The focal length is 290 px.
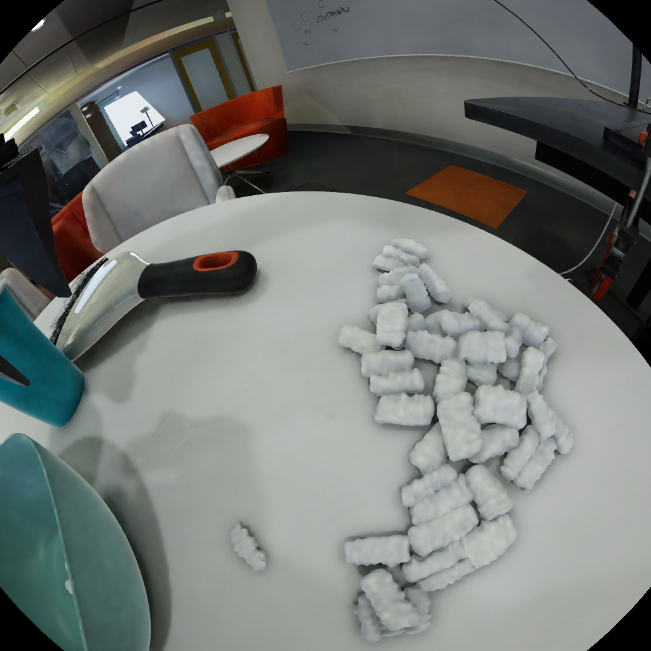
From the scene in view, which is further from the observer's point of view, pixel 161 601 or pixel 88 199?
pixel 88 199

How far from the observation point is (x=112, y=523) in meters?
0.091

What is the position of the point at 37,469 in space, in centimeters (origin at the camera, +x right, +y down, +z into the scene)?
(-19.6, 9.8, 10.6)

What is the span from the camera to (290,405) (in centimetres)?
14.7

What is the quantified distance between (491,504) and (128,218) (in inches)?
48.39

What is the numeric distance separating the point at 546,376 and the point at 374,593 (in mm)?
132

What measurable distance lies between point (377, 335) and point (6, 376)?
0.622 feet

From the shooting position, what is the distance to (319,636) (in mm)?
72

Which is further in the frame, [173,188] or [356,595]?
[173,188]

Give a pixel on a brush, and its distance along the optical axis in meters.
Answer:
(105, 300), 0.200 meters

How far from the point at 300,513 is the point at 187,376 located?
114 millimetres

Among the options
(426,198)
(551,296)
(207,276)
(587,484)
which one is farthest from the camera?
(426,198)

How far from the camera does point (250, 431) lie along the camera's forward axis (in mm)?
142

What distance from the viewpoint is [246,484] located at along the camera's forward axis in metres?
0.125

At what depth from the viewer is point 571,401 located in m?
0.108

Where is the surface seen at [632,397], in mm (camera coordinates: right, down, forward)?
(176, 41, 93)

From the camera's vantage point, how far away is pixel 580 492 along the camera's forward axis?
80mm

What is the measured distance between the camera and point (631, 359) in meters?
0.104
